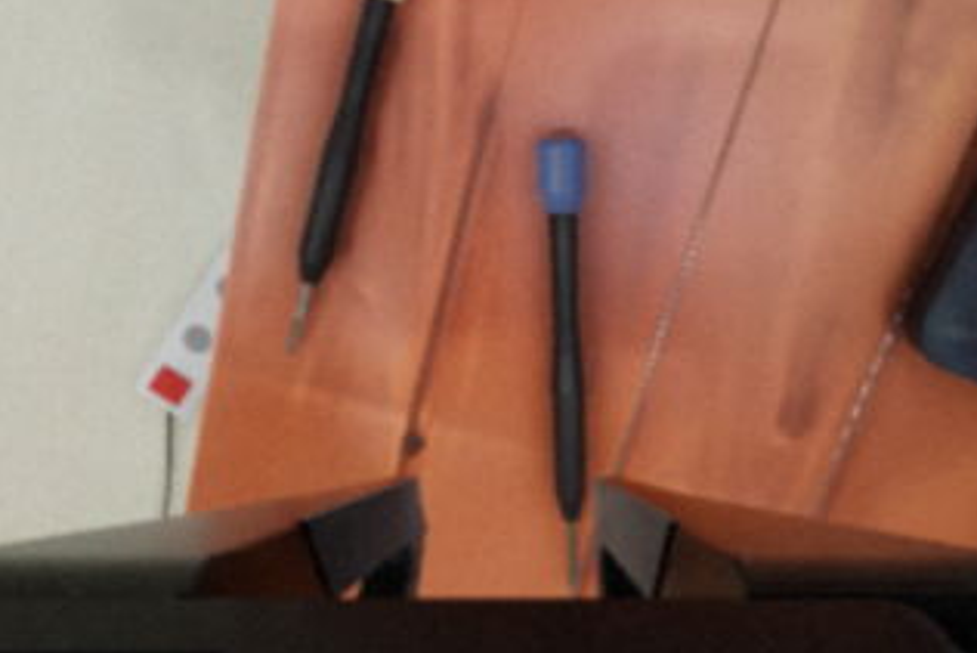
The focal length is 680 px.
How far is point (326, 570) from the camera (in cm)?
6.9
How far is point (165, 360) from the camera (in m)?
0.640
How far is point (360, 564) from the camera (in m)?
0.081
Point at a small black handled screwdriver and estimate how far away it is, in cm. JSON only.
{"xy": [564, 205], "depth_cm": 16.6}
